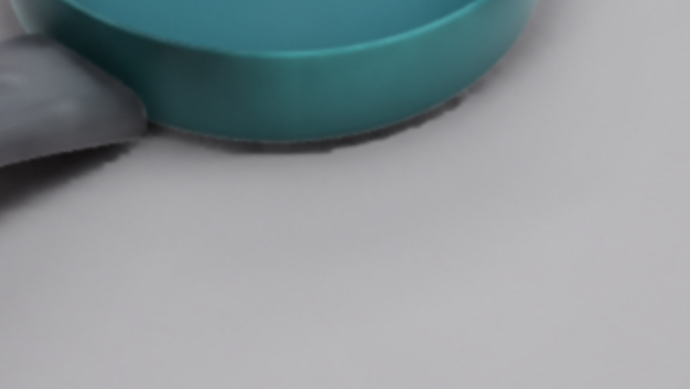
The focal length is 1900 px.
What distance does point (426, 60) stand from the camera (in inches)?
13.94

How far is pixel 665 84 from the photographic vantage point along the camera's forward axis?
37.8 cm

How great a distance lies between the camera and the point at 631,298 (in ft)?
1.117

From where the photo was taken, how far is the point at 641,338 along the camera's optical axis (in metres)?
0.334

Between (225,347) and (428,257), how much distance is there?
42mm

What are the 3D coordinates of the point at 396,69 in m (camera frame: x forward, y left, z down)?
(0.352, -0.009, -0.023)

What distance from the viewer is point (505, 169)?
0.362 metres

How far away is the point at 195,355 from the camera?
13.02 inches

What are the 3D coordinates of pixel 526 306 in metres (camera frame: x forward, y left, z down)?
(0.339, -0.032, 0.020)

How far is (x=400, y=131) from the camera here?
14.50 inches

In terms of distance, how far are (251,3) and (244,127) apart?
0.135 feet

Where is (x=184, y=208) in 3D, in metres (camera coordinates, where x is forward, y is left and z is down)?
(0.354, 0.030, 0.003)

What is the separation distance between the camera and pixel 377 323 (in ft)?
1.102

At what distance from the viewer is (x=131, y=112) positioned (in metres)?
0.357

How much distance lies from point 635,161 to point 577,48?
0.033 meters

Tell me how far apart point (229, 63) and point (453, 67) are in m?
0.045

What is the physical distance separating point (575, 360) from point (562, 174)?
4.5 cm
